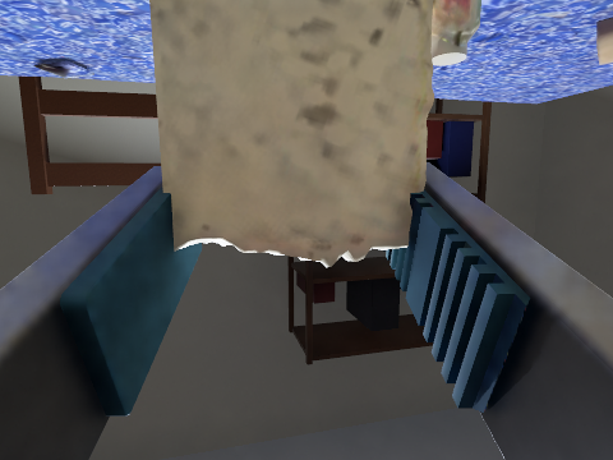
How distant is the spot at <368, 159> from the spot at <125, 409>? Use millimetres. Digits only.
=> 57
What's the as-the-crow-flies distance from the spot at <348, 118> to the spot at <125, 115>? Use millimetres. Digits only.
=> 979
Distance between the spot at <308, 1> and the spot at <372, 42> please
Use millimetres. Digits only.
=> 14
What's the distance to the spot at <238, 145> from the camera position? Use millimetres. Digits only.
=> 64
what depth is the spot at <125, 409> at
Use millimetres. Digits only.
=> 45
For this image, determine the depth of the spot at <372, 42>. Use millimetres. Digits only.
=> 63
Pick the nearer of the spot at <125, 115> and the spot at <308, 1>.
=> spot at <308, 1>
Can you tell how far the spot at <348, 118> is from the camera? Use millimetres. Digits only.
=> 65
